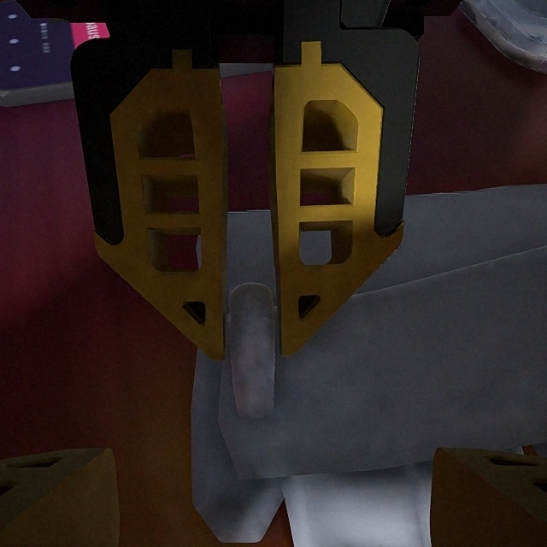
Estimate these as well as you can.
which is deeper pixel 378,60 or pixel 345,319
Pixel 345,319
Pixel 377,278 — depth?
~17.4 centimetres
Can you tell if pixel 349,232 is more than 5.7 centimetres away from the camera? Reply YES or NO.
YES
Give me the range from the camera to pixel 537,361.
~13.9 centimetres
